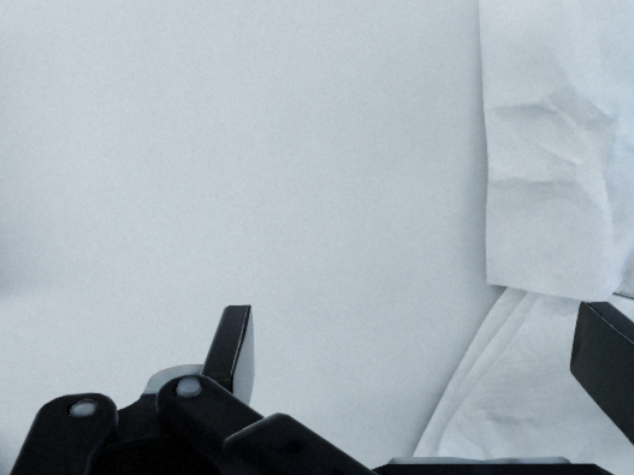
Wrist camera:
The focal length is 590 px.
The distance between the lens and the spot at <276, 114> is 0.314 meters.
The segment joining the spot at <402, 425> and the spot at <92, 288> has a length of 0.206 meters.
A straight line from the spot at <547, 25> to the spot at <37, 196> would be 0.277 meters long.
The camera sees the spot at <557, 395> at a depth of 0.357 meters.
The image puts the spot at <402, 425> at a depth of 0.373 meters.
